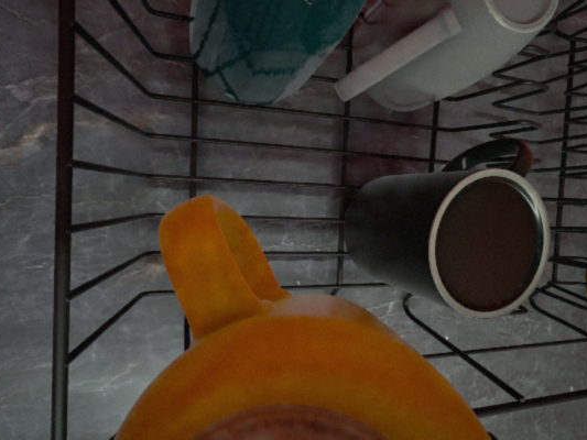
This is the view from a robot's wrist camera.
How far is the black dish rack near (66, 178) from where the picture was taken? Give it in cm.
Approx. 13.5 centimetres
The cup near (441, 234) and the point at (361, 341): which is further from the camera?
The cup near (441, 234)
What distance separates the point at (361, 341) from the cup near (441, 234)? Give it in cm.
Approx. 13.5 centimetres
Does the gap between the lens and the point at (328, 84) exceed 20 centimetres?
Yes
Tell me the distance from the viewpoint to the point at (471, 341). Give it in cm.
Approx. 35.6 centimetres
